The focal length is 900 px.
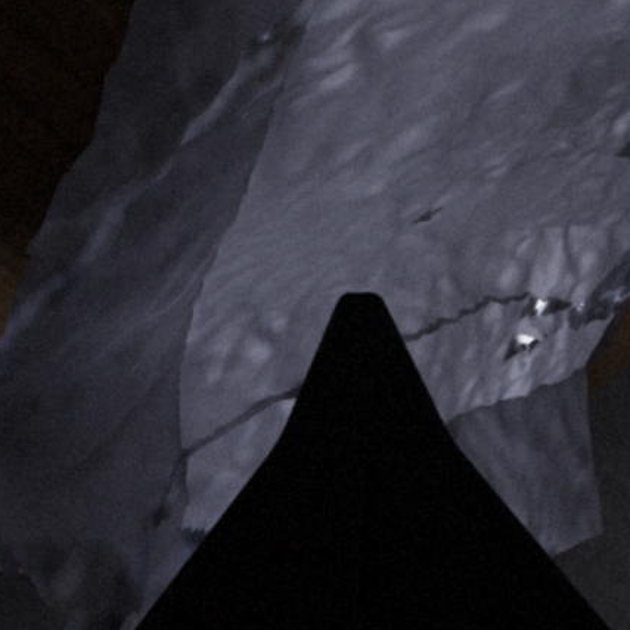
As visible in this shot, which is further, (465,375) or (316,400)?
(465,375)

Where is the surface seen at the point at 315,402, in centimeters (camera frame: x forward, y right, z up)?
(8.7, 0.0, -0.8)

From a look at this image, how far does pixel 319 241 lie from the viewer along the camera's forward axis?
0.207 meters

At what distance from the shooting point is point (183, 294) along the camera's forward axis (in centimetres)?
18.1

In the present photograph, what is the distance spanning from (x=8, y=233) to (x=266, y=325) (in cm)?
10.9

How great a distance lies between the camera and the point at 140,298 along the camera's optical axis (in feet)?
0.502

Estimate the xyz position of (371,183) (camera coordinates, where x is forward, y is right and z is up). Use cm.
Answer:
(19.4, 1.2, 2.9)

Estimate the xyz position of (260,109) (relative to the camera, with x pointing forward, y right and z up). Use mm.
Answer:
(148, -9, 34)

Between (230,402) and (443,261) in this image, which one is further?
(443,261)

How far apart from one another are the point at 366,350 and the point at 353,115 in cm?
8.5

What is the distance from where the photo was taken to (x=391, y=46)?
0.158 metres

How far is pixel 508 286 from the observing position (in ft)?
0.957

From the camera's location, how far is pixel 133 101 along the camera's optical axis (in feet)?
0.364

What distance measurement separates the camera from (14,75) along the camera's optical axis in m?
0.239

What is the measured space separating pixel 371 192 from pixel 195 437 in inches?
3.00

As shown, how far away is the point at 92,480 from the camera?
0.600 feet

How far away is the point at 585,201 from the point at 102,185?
19.2 centimetres

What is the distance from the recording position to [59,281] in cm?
12.6

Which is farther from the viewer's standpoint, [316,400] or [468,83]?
[468,83]

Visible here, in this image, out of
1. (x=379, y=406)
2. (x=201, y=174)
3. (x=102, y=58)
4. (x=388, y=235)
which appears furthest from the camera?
(x=102, y=58)

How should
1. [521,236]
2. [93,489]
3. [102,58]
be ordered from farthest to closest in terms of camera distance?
1. [521,236]
2. [102,58]
3. [93,489]

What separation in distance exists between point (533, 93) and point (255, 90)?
90 mm

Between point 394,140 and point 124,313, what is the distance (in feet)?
0.230
